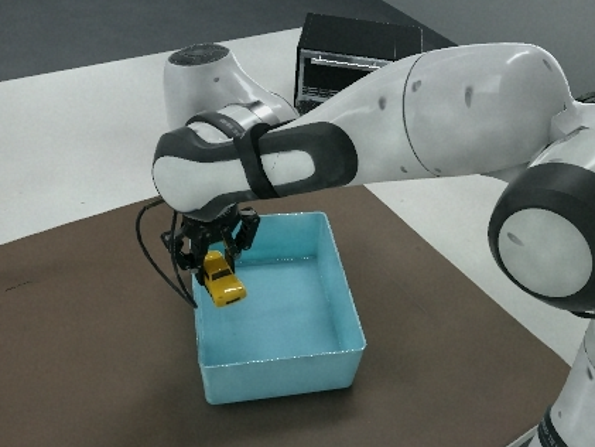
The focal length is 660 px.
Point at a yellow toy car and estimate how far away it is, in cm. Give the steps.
Position in the image: (222, 290)
Opposite edges: (205, 286), (232, 271)
Apparent size = √((232 − 205)² + (286 − 271)²) = 31 px
Real size ≈ 4.5 cm
Distance from the camera = focal length × real size / apparent size = 660 × 4.5 / 31 = 95.8 cm
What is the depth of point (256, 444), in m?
0.931
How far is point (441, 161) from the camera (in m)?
0.541
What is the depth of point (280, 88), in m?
1.741
